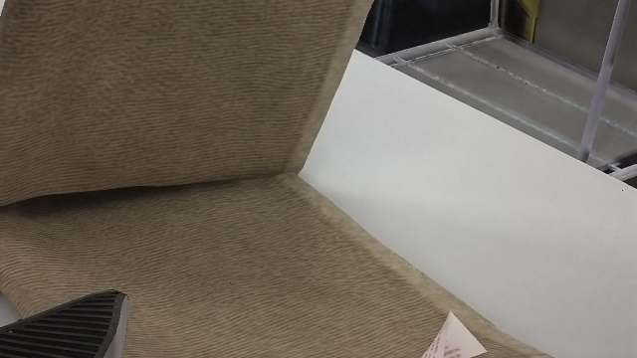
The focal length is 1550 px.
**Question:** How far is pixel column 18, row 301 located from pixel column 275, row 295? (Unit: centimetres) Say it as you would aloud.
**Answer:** ten centimetres

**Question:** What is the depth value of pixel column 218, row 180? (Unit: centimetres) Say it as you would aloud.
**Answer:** sixty-nine centimetres

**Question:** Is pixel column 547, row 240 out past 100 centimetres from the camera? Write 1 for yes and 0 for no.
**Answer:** 0

